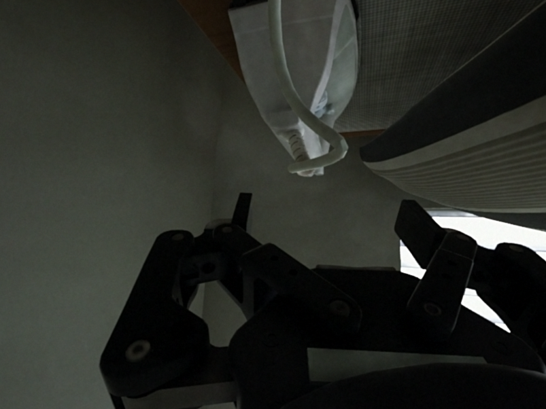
Q: State how much farther from the camera the white iron cord located at x=323, y=160 is than the surface at x=483, y=282. Reply in plain English.
A: The distance from the camera to the white iron cord located at x=323, y=160 exceeds that to the surface at x=483, y=282 by 3.2 cm.
Q: Is the surface at x=446, y=273 at a shallower depth than the surface at x=275, y=166?
A: Yes.
Q: i need the depth for the surface at x=191, y=293
Reply in plain English.
A: The camera sees the surface at x=191, y=293 at a depth of 11.2 cm.
Q: Depth of the surface at x=156, y=32 from the viewer? Reply in plain English.
A: The range from the camera to the surface at x=156, y=32 is 56.2 cm.
Q: Range to the surface at x=253, y=358? Reply in plain English.
A: The depth of the surface at x=253, y=358 is 6.6 cm.
Q: What distance separates the surface at x=188, y=251 from the camera? Reply in plain English.
A: Looking through the camera, the surface at x=188, y=251 is about 10.4 cm away.
Q: For the log: distance between the white iron cord located at x=323, y=160 and the surface at x=253, y=358? Reply in plain English.
A: As the crow flies, the white iron cord located at x=323, y=160 to the surface at x=253, y=358 is 10.4 cm.
